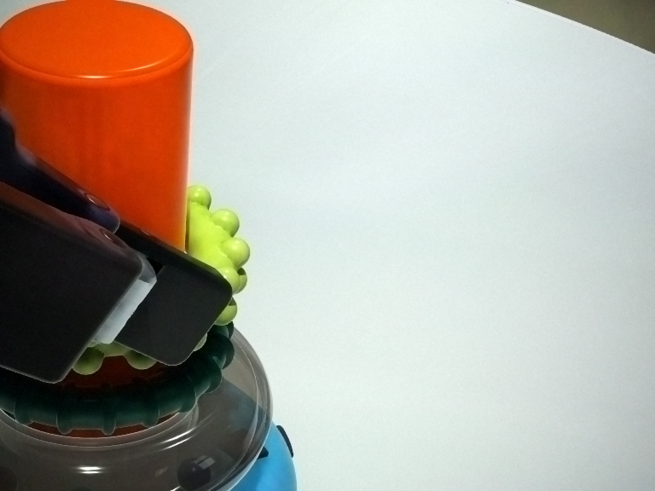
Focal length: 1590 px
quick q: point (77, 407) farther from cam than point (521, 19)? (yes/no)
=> No
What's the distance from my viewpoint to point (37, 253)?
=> It's roughly 26.0 centimeters from the lens.
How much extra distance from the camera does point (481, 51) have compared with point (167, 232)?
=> That's about 45.6 centimeters.
